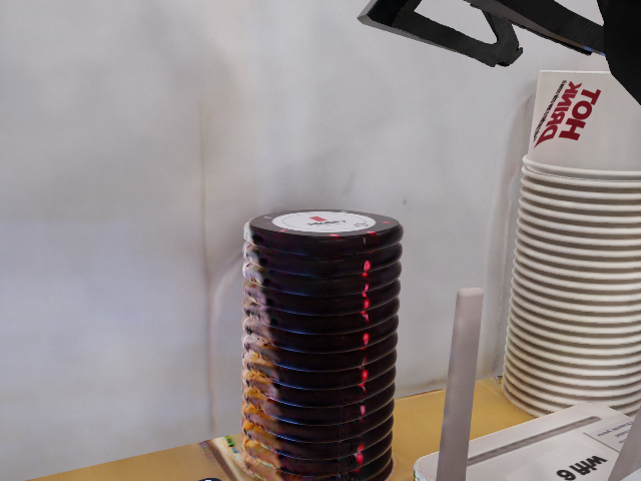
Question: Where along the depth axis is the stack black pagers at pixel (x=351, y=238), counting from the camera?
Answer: 43.9 cm.

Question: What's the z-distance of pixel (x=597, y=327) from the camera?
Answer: 56.5 cm.

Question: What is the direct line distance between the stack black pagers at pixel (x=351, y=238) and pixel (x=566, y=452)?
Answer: 21.7 cm.

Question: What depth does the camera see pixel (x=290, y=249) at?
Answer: 44.2 cm.

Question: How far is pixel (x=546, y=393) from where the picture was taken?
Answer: 59.4 cm.

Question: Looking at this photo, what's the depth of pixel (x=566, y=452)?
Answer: 48.5 cm.

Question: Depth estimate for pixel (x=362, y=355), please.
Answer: 46.5 cm.

